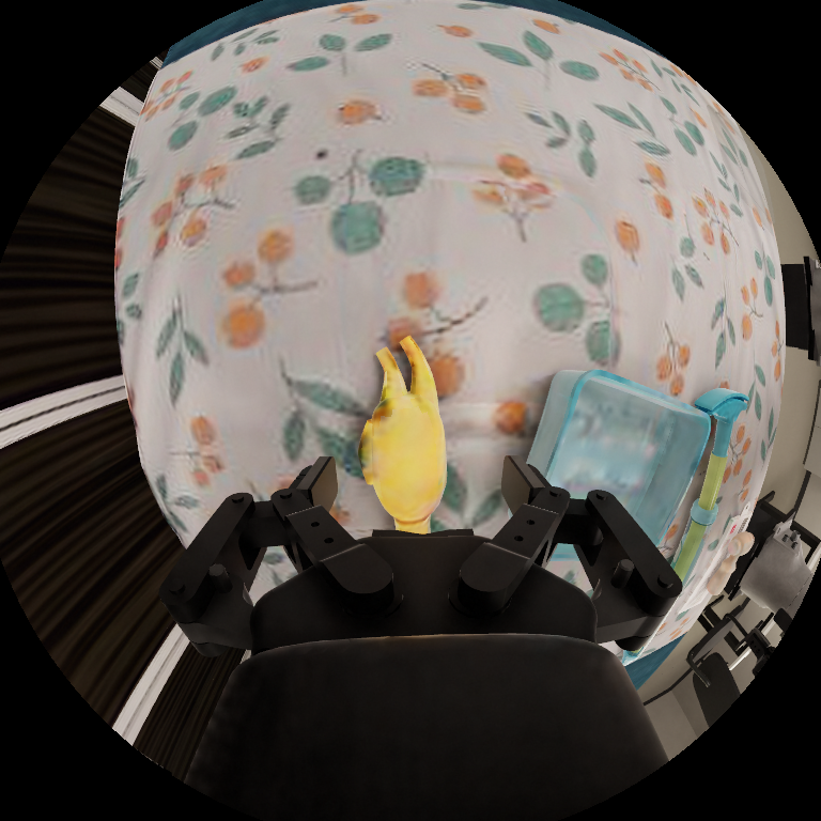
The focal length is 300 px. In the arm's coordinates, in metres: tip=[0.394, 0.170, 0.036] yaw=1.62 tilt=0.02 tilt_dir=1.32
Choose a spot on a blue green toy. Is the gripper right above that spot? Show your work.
Blue green toy: pixel (693, 530)
Where the gripper would land: (418, 449)
Offset right in the image ≈ 0.276 m
Offset up in the image ≈ -0.098 m
Image right, in the arm's axes = (cos(yaw), sin(yaw)) = (cos(1.62), sin(1.62)) = (-0.049, 0.999)
Image up, in the arm's axes = (-sin(yaw), cos(yaw)) = (-0.999, -0.049)
Move = offset right * image right + offset up * image up = 0.276 * (-0.049, 0.999) + (-0.098) * (-0.999, -0.049) = (0.084, 0.281) m
Target = tip + move = (0.394, 0.170) + (0.084, 0.281) = (0.478, 0.451) m
Length of the move = sqrt(0.084^2 + 0.281^2) = 0.293 m
Lined up (within 0.02 m)? 0.293 >= 0.02, so no
